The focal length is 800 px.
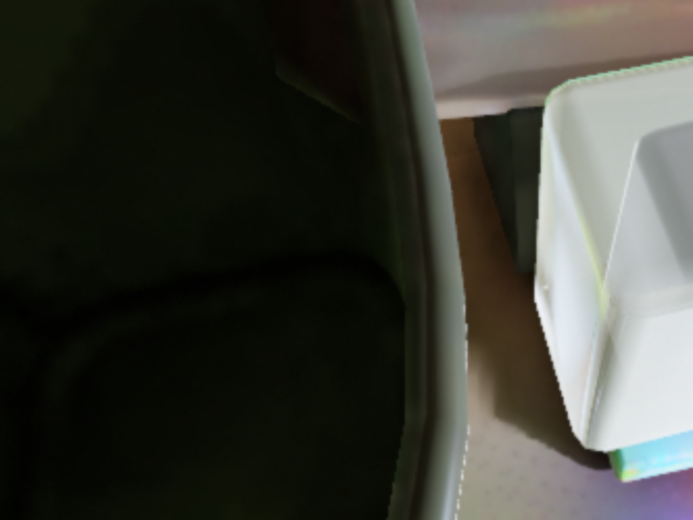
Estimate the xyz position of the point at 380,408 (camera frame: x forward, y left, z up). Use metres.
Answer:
(0.181, -0.008, -0.032)

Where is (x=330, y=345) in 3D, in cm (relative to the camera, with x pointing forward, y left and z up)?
(18.9, 0.2, -1.9)

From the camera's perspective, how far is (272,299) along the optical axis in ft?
0.65

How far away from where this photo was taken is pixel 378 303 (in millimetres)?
191

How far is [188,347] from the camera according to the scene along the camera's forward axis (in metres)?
0.20

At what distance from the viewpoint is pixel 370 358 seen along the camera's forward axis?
186mm

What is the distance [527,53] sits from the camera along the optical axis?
11.5 centimetres

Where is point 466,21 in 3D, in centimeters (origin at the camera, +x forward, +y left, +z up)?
(10.9, -1.7, 3.4)

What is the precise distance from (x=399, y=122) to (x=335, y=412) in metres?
0.14

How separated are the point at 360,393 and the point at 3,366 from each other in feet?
0.25

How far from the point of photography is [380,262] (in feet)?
0.61

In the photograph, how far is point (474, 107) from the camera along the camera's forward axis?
0.13m

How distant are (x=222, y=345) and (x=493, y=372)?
2.46 inches

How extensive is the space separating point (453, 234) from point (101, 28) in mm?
105

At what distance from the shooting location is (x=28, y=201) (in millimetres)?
167

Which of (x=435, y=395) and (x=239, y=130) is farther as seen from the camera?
(x=239, y=130)

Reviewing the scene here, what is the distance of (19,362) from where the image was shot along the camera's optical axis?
0.640 feet

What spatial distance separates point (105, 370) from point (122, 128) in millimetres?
68

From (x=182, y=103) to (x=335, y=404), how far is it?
0.243 feet
